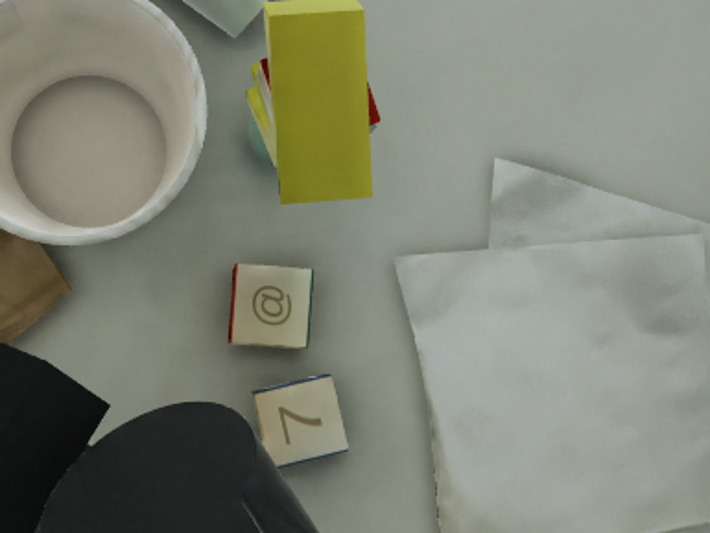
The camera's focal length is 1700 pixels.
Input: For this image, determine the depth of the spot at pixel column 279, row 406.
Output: Approx. 64.1 centimetres
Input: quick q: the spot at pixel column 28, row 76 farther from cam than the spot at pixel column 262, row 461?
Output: Yes
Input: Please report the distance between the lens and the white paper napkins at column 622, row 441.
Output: Approx. 68.1 centimetres
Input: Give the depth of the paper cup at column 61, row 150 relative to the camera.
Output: Approx. 66.3 centimetres
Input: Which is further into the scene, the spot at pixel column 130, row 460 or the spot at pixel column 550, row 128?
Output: The spot at pixel column 550, row 128
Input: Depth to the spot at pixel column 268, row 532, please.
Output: Approx. 39.4 centimetres
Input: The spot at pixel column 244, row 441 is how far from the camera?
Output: Approx. 40.0 centimetres
